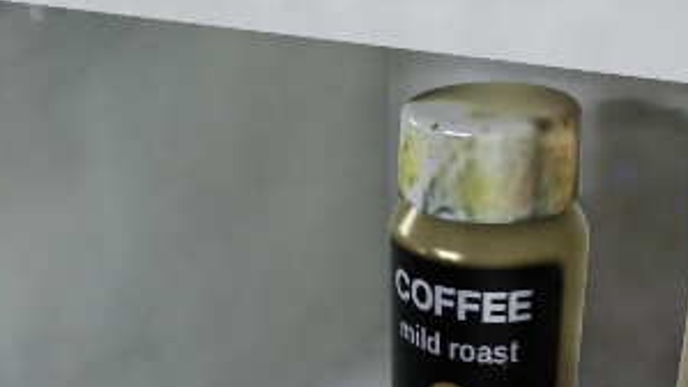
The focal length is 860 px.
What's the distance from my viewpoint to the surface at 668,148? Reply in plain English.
The surface at 668,148 appears at a camera distance of 15.3 inches.
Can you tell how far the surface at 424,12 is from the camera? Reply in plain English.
The distance between the camera and the surface at 424,12 comes out to 6.1 inches.
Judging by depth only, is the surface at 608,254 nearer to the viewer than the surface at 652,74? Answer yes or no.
No
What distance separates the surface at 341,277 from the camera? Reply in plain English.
Measured from the camera, the surface at 341,277 is 19.3 inches away.
